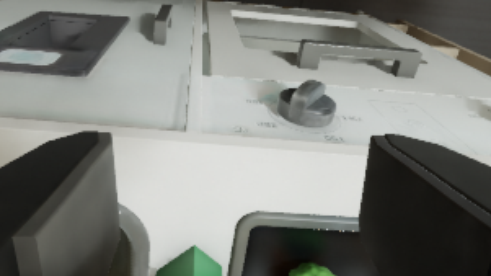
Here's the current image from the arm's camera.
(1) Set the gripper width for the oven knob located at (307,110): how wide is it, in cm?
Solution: 4.1 cm.
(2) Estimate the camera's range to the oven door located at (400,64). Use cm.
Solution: 35.5 cm.
